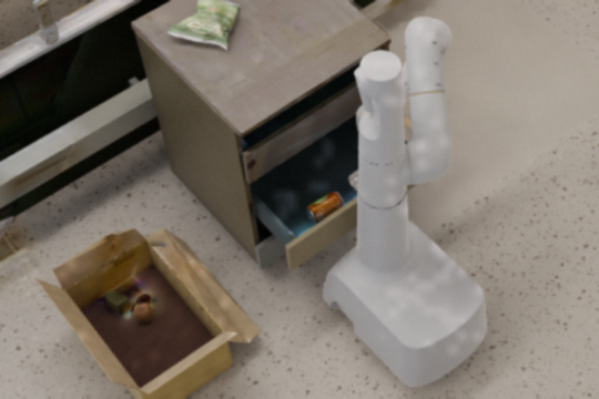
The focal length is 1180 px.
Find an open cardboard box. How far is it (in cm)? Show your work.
Pixel: (186, 265)
Opposite edges: (99, 240), (207, 383)
Size in the image = sqrt((207 - 99)**2 + (383 - 240)**2) = 179 px
True size ~ 61.6 cm
Depth = focal length * true size / size in the image = 1180 * 61.6 / 179 = 406.1 cm
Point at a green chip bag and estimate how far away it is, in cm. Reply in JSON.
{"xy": [219, 13], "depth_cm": 386.2}
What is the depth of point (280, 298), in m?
4.293
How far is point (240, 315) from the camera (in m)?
4.125
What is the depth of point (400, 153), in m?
3.526
